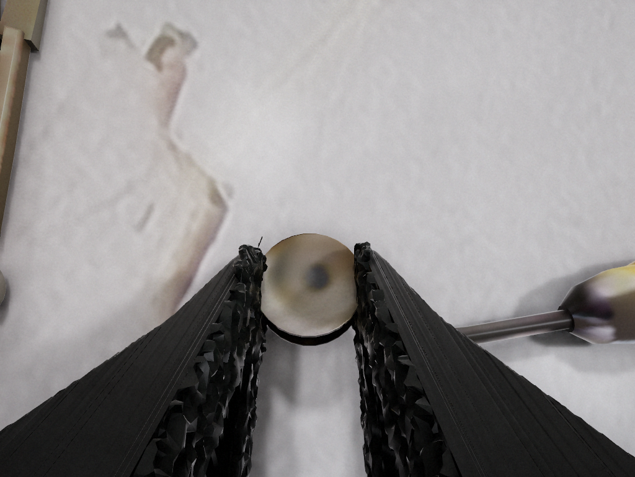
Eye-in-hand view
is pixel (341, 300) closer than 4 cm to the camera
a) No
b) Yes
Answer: a) No
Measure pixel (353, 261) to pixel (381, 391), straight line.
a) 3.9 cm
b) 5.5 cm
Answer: a) 3.9 cm
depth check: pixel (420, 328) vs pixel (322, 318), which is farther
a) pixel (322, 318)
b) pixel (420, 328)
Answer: a) pixel (322, 318)
